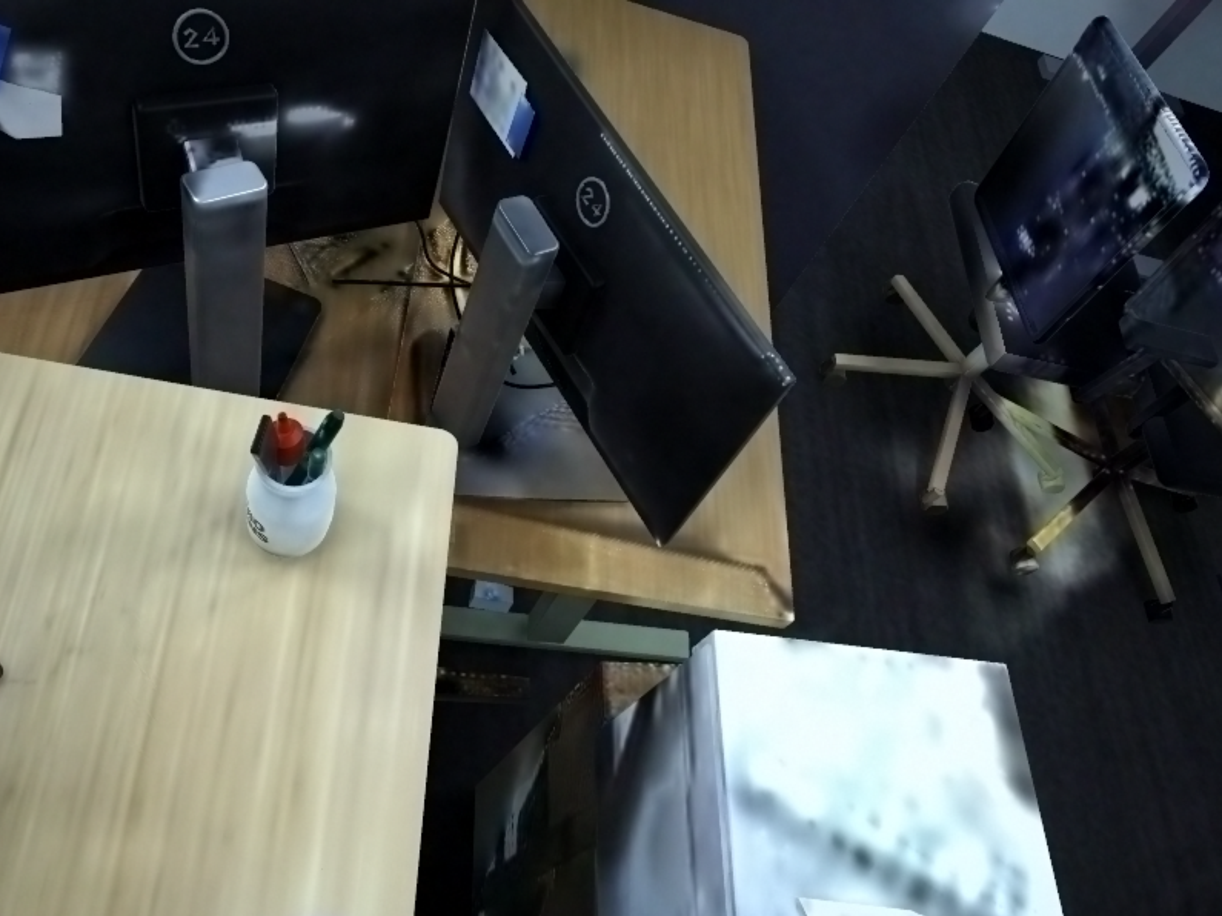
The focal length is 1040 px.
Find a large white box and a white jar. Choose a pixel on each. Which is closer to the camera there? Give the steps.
Large white box: pixel (927, 815), depth ≈ 94.6 cm
White jar: pixel (278, 529), depth ≈ 76.0 cm
Depths: 76.0 < 94.6
Closer: white jar
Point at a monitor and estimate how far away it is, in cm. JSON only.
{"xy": [571, 252], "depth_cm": 100.6}
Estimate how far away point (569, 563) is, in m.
1.202
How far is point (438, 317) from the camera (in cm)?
130.5
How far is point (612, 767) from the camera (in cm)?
112.4
